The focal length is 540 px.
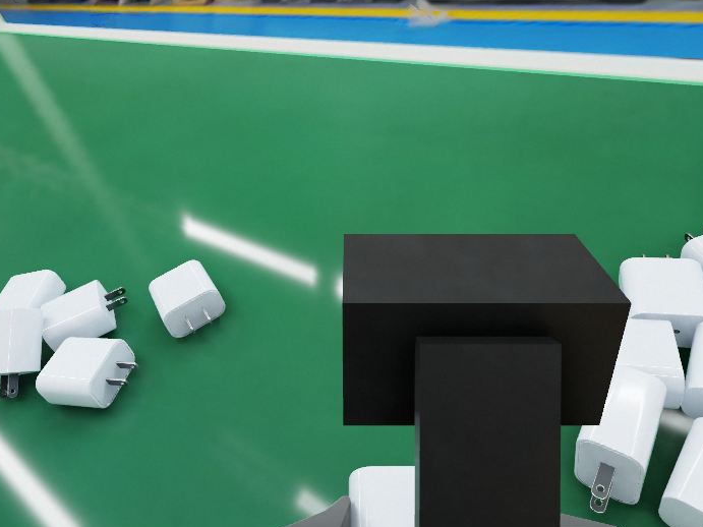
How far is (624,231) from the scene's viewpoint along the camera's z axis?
0.37m

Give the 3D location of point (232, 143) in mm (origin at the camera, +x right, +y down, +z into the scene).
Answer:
(-133, -134, 592)

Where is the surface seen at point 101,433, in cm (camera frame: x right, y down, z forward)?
(-15.5, 10.5, 34.6)

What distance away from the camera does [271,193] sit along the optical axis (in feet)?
1.65

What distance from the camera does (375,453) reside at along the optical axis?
0.30 metres

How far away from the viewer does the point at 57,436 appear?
352 millimetres

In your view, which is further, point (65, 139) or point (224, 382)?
point (65, 139)

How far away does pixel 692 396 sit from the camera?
262mm

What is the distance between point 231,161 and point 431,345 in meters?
0.52

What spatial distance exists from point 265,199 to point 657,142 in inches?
13.24

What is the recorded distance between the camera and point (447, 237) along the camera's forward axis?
0.10 metres

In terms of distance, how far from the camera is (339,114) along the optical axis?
1.930 feet

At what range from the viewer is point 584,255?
91 millimetres

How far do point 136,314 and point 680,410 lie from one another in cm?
35.9

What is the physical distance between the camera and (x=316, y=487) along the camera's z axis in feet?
0.95

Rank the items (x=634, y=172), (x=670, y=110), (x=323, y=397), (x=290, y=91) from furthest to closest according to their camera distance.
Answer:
(x=290, y=91) > (x=670, y=110) > (x=634, y=172) > (x=323, y=397)

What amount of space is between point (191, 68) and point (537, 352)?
836 mm

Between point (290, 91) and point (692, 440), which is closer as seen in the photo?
point (692, 440)

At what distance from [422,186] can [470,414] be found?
15.41 inches

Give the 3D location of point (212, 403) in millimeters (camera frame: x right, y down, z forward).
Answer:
(-86, 86, 344)

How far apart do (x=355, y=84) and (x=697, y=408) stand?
49.3cm

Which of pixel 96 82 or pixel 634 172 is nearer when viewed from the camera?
pixel 634 172

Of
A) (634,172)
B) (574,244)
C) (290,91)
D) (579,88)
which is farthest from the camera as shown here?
(290,91)
